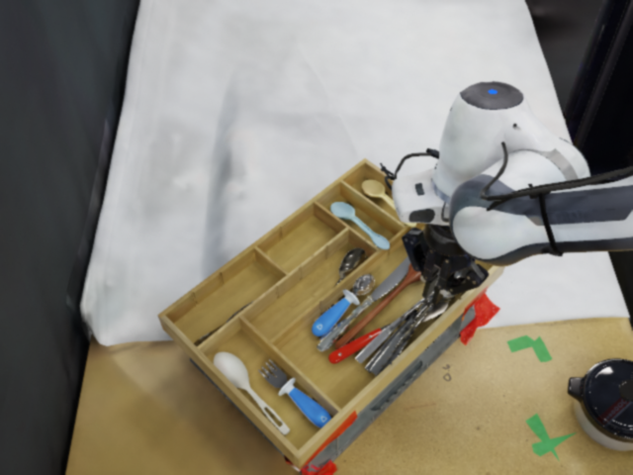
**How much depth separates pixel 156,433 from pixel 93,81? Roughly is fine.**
9 inches

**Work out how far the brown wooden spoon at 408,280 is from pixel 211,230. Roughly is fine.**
16 inches

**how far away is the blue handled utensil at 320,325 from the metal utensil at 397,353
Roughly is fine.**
5 inches

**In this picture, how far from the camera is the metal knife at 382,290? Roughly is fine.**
43 inches

